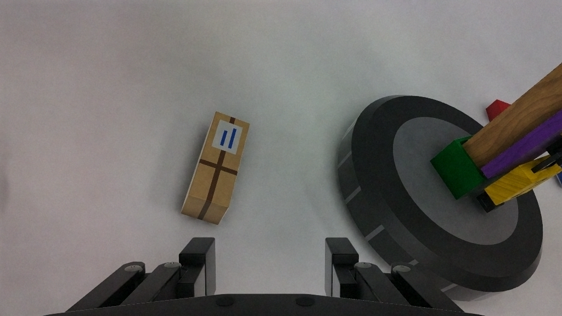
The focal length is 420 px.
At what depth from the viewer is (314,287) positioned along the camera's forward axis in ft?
0.816

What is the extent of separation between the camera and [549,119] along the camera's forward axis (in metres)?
0.222

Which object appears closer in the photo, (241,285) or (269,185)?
(241,285)

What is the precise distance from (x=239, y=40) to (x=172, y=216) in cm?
16.9

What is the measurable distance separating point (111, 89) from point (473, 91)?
351 mm

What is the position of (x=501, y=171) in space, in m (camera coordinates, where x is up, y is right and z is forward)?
(-0.008, 0.133, 0.256)

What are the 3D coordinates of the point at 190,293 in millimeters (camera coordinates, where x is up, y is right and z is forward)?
(-35, -23, 110)

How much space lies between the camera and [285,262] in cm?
25.1

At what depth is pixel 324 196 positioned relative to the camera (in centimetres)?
28.9

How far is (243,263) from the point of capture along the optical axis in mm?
241

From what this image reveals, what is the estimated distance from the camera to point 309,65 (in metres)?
0.363

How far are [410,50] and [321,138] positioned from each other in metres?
0.184

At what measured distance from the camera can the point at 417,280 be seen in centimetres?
10.5

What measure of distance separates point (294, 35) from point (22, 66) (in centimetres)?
21.5

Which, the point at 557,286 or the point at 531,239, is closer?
the point at 531,239

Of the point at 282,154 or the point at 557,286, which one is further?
the point at 557,286

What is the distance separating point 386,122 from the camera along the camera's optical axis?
0.303 m
